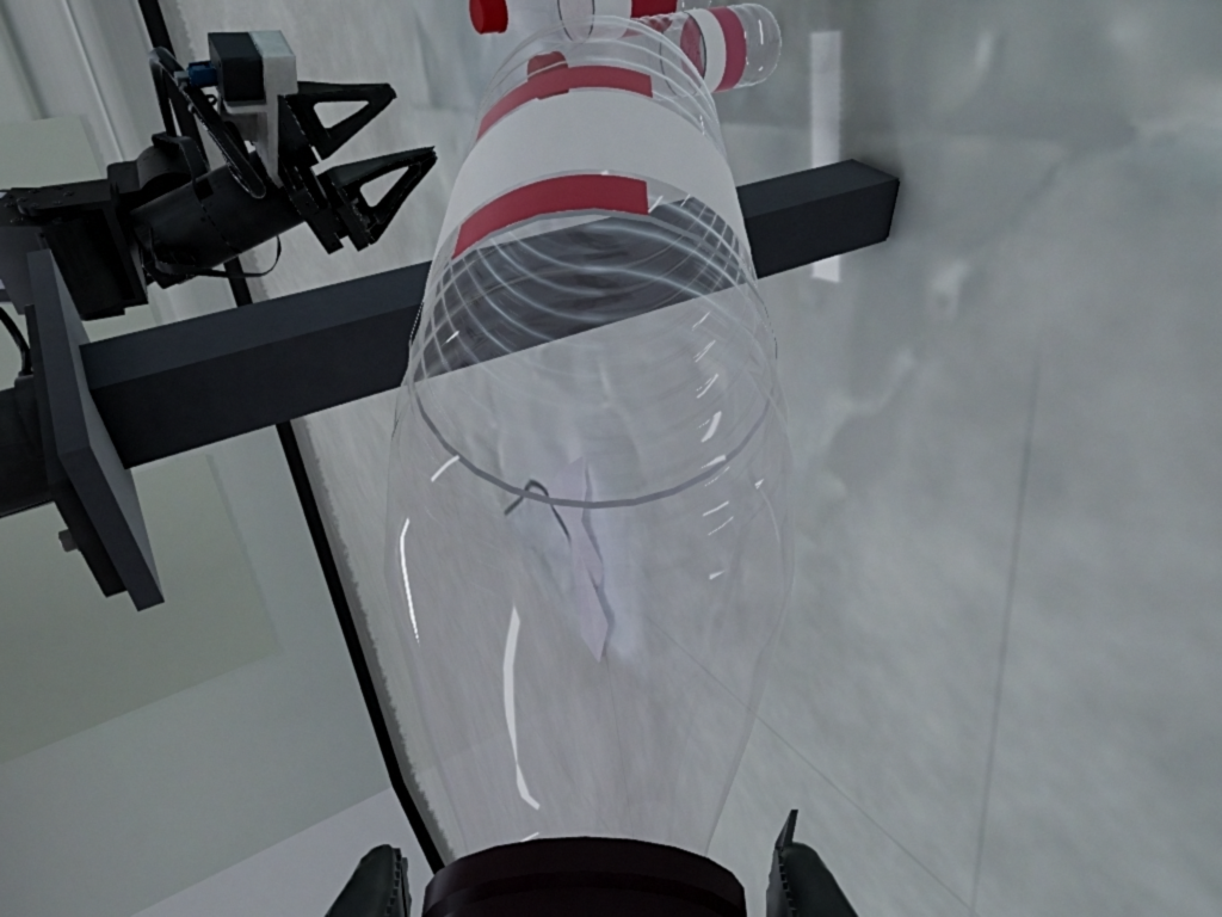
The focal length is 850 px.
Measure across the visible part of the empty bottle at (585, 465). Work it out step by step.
Real size ≈ 5.4 cm
Edge pixels: (389, 465), (793, 465)
Size in the image = 793 − 389 = 404 px
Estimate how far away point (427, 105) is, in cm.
147.9
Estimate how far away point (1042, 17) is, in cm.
52.3
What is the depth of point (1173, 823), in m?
0.63
